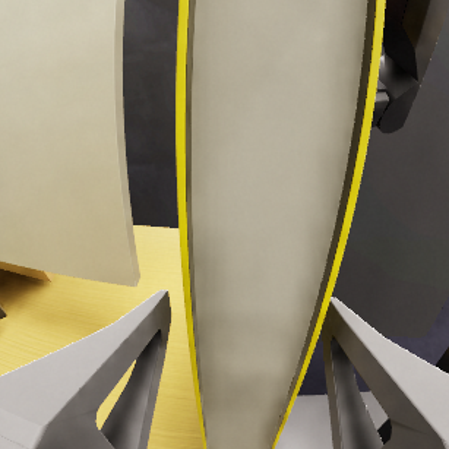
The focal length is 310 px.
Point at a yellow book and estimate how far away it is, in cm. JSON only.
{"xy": [249, 19], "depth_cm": 5.4}
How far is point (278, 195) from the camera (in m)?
0.07
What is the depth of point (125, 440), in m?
0.07
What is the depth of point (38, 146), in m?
0.21
